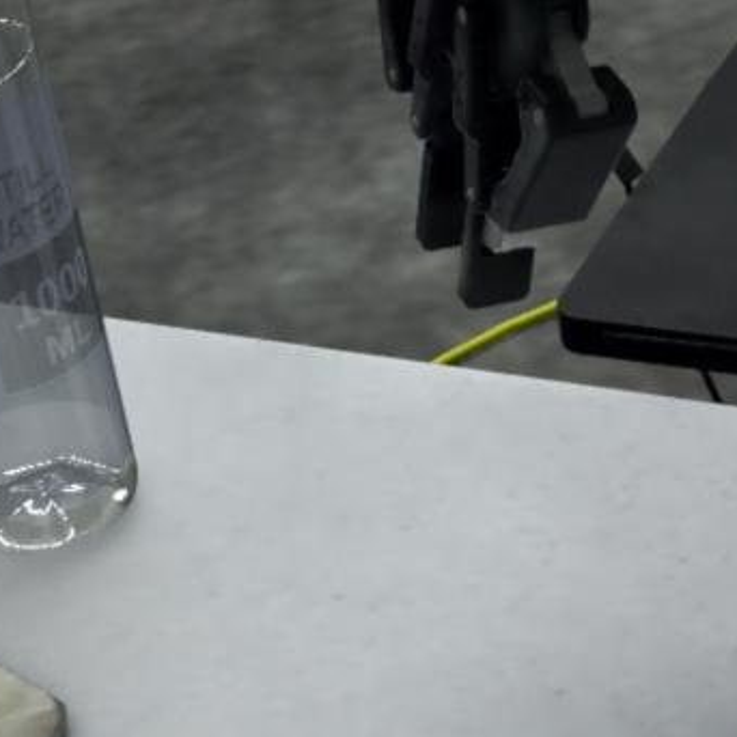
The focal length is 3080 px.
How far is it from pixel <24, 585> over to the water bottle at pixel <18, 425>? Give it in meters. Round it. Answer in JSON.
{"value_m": 0.07}
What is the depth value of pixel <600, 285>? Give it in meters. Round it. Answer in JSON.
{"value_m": 1.31}
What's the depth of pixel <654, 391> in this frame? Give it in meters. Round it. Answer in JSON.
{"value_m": 2.69}
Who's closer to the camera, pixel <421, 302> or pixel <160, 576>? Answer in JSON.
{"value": "pixel <160, 576>"}
